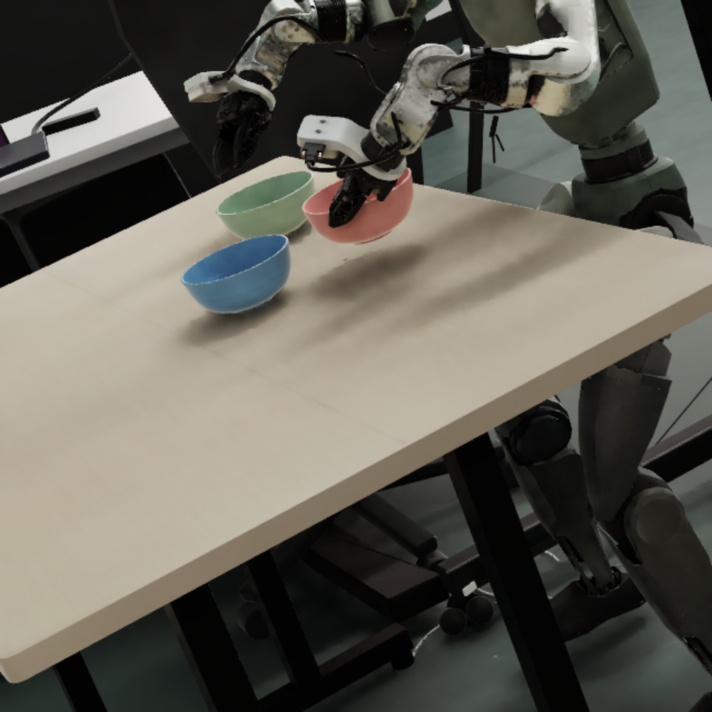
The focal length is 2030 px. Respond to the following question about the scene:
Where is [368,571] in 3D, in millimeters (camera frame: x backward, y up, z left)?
(-3250, -344, -20)

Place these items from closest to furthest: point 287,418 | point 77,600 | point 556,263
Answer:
point 77,600, point 287,418, point 556,263

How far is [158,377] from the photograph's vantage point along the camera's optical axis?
87.97 inches

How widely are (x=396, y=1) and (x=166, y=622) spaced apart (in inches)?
52.29

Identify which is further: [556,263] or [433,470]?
[433,470]

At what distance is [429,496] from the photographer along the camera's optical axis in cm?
363.2

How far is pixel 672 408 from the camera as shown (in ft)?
11.850

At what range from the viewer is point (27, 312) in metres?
2.688

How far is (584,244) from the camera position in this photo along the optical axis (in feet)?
7.027

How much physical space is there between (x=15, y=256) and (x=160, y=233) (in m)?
1.319

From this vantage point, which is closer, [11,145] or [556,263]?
[556,263]

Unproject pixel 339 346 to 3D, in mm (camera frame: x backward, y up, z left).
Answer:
(-2116, 10, 17)

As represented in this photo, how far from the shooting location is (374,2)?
268.2cm

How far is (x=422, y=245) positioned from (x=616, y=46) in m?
0.326

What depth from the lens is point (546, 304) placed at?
6.606 feet

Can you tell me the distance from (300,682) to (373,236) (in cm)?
94.2

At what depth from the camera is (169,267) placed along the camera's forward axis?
2.642 metres
